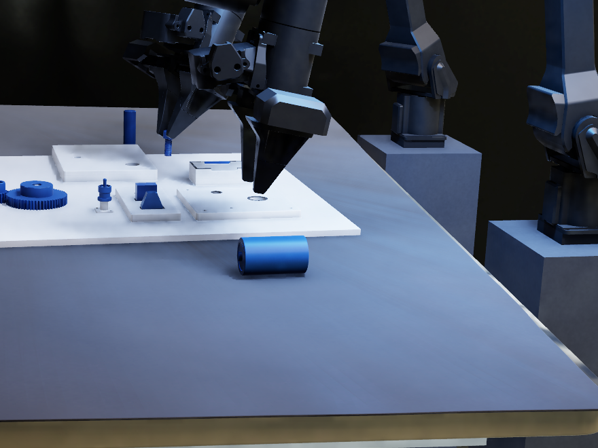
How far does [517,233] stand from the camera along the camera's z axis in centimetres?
122.7

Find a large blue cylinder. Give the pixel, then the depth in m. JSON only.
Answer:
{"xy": [264, 263], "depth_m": 1.026}

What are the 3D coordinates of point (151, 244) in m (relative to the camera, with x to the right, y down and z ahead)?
(-0.140, 0.019, 1.122)

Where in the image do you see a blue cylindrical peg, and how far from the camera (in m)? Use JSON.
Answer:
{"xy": [128, 122], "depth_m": 1.548}

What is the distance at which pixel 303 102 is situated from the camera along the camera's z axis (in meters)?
1.019

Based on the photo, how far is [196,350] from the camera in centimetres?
85.6

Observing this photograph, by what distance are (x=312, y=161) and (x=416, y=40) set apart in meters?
0.232

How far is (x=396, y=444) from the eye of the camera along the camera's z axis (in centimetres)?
81.6

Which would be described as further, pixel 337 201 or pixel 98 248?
pixel 337 201

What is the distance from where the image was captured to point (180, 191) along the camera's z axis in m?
1.269

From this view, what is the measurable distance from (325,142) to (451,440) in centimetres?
88.7

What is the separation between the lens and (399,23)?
1.606m

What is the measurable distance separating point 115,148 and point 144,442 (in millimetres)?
749

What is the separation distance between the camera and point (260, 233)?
115.5cm

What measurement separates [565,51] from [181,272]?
433 millimetres

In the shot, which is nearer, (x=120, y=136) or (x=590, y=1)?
(x=590, y=1)

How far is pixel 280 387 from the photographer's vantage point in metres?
0.795

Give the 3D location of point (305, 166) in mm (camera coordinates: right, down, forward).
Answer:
(8, -73, 1498)

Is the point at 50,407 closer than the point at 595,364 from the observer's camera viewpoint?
Yes
